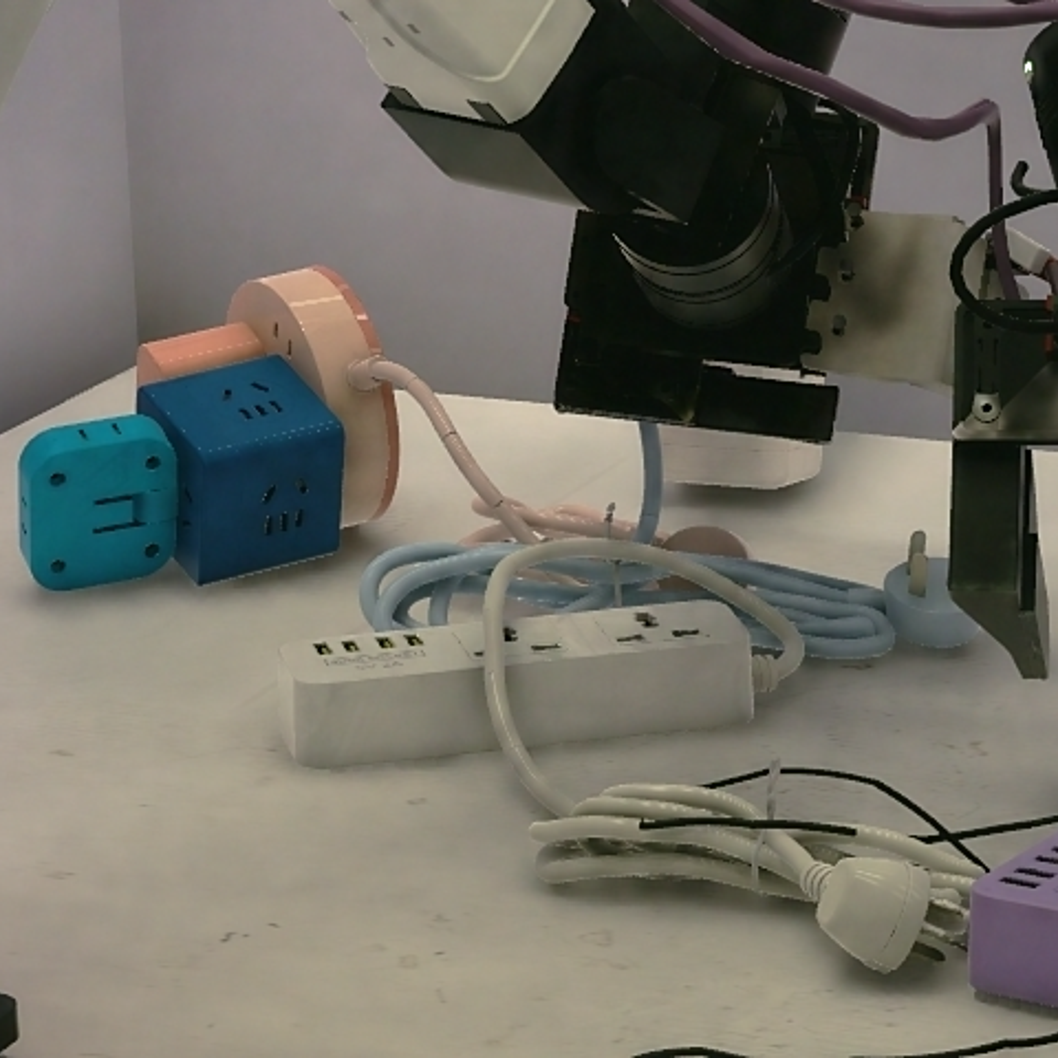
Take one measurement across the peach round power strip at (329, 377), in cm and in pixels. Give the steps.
Physical span: about 9.6 cm
Edge pixels: (271, 275), (394, 492)
Span in pixels = sqrt((394 - 271)^2 + (492 - 275)^2) = 249 px
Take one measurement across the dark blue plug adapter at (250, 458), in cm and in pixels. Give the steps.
Physical span: about 7.9 cm
Edge pixels: (227, 365), (277, 568)
Span in pixels = sqrt((277 - 227)^2 + (568 - 365)^2) = 209 px
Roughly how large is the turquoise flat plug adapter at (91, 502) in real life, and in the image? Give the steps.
Physical span: about 5.9 cm
Edge pixels: (20, 508), (178, 496)
Span in pixels = sqrt((178 - 20)^2 + (508 - 496)^2) = 158 px
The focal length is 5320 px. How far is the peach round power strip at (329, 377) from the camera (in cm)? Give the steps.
Depth = focal length * physical span / span in pixels = 5320 * 9.6 / 249 = 205.1 cm
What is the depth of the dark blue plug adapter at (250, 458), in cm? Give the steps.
Depth = focal length * physical span / span in pixels = 5320 * 7.9 / 209 = 201.1 cm
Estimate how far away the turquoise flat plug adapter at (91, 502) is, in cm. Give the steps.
Depth = focal length * physical span / span in pixels = 5320 * 5.9 / 158 = 198.7 cm
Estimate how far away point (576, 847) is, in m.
1.698
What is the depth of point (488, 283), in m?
2.276
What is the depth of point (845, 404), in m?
2.226
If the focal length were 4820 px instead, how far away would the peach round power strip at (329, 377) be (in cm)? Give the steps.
Depth = focal length * physical span / span in pixels = 4820 * 9.6 / 249 = 185.8 cm
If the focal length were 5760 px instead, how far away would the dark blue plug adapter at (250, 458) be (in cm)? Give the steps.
Depth = focal length * physical span / span in pixels = 5760 * 7.9 / 209 = 217.7 cm
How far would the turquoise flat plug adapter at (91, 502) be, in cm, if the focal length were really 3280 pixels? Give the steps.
Depth = focal length * physical span / span in pixels = 3280 * 5.9 / 158 = 122.5 cm
